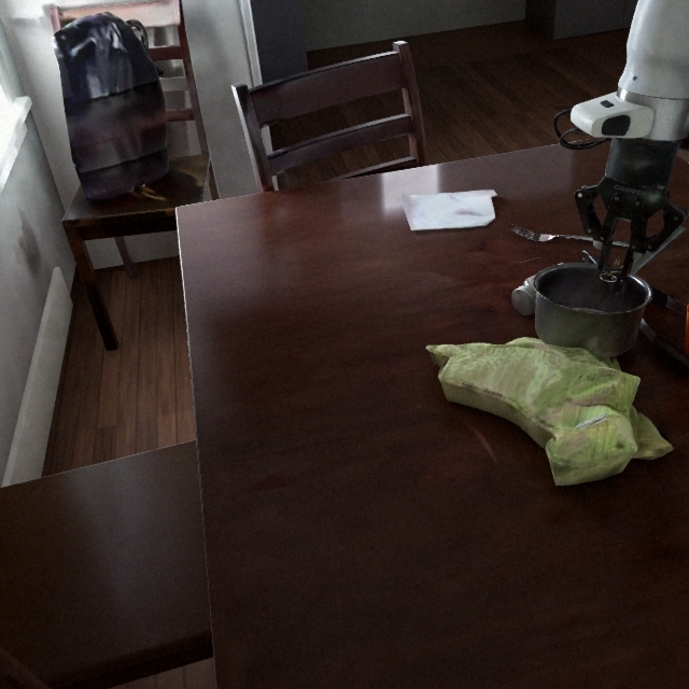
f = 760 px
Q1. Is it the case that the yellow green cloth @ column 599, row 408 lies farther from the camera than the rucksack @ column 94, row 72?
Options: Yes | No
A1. No

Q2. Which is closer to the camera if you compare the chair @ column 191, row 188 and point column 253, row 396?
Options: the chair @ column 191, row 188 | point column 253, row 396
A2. point column 253, row 396

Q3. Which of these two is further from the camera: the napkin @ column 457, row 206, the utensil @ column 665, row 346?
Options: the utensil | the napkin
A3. the napkin

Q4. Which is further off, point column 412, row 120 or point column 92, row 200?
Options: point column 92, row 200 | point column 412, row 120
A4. point column 92, row 200

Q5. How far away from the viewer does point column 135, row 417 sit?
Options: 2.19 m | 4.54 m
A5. 2.19 m

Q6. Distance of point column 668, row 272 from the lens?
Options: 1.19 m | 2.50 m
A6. 1.19 m

